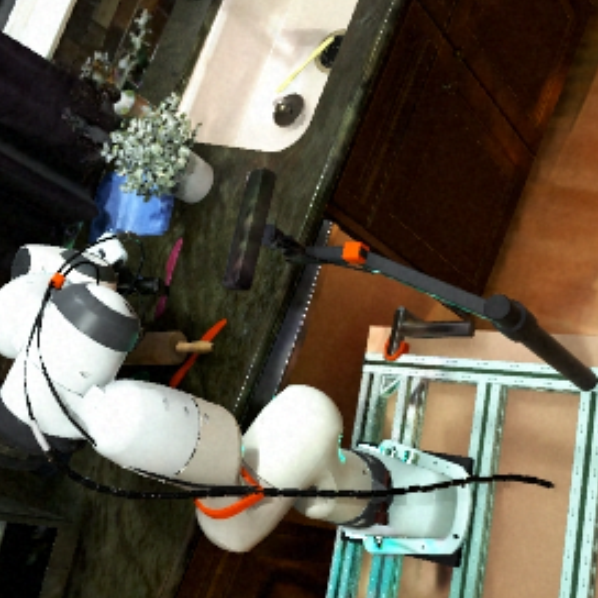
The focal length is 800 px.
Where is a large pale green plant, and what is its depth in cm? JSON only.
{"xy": [183, 181], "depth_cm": 160.4}
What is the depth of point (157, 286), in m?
1.489
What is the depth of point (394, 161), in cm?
164.2
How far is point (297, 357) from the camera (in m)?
1.492
